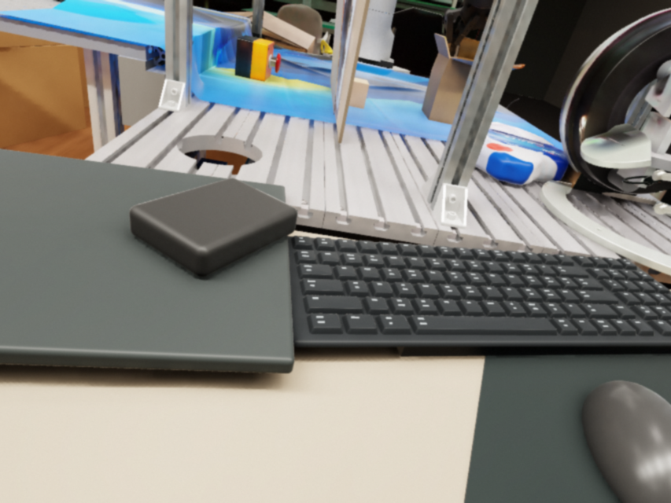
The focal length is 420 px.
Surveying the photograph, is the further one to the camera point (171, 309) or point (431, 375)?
point (431, 375)

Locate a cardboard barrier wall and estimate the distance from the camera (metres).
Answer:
[352,16], 0.639 metres

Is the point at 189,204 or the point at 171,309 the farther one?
the point at 189,204

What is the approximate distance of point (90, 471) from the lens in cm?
18.4

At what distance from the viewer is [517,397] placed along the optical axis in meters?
0.269

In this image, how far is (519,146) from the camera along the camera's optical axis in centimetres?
64.3

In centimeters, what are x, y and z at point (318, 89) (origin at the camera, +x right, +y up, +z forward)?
(-3.7, 36.3, 92.9)

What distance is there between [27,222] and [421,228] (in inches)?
13.27

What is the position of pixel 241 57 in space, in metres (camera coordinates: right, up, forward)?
(-0.194, 0.398, 0.854)

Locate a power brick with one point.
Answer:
[225,221]

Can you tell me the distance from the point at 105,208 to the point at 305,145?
12.42 inches

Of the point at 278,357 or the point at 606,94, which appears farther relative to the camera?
the point at 606,94

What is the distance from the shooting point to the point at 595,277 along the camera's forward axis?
398 millimetres

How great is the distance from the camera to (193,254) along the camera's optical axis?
0.259m

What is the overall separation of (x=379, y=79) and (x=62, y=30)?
835 mm

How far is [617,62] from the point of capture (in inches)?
20.76

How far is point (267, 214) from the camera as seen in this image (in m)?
0.310

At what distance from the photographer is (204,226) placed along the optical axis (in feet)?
0.910

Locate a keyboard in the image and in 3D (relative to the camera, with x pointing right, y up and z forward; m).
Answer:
[609,300], at (0.238, -0.043, 0.360)

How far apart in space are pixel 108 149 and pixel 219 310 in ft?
0.964
